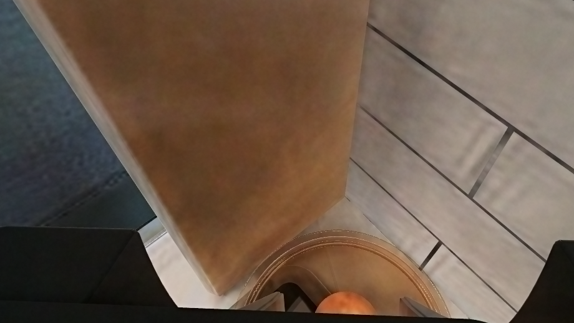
Up or down from the gripper's aim in the wrist cam: how far to the spot at (46, 68) in centimetres?

2.2 centimetres up

Is the spot at (382, 233) left or right of the robot hand?

Right

Looking at this frame, how far are the fingertips from the spot at (355, 28) in centimetres?

9.4 centimetres

hmm, the spot at (46, 68)... left of my hand or right?

Left

